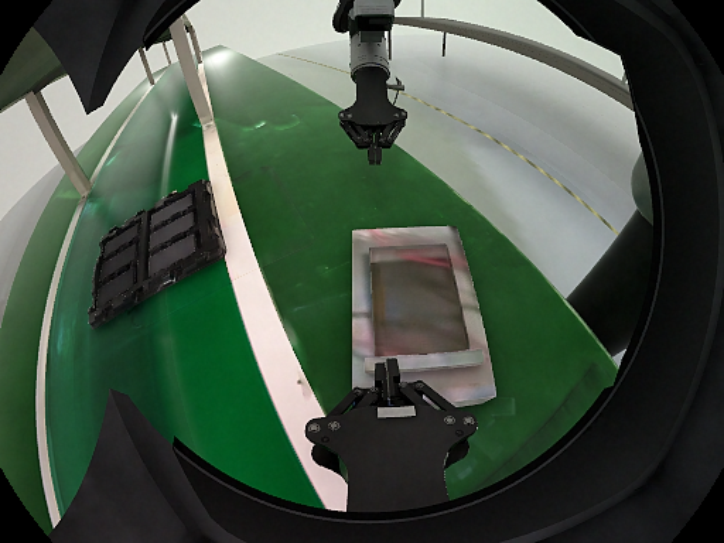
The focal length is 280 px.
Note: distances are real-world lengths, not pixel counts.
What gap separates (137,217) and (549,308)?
0.667 meters

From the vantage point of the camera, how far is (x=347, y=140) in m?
0.507

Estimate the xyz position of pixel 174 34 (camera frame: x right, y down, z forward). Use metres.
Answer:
(-0.466, -0.589, 0.416)

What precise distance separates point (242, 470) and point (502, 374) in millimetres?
266

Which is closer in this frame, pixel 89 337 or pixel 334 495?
pixel 334 495

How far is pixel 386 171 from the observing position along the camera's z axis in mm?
437

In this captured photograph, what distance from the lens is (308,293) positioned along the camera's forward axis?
311 millimetres

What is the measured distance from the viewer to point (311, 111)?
0.616m

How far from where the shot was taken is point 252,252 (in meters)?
0.350

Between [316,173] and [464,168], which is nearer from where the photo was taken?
[316,173]

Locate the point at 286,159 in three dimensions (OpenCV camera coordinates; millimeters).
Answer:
(-139, -207, 481)

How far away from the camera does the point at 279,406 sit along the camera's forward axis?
0.237m

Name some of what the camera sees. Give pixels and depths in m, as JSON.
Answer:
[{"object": "black tray", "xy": [201, 204], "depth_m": 0.404}]

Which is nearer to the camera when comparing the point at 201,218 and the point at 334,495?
the point at 334,495

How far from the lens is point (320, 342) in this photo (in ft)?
0.905

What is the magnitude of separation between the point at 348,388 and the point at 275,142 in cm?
49.9

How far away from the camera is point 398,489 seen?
93mm

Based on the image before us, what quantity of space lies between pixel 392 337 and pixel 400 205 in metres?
0.207
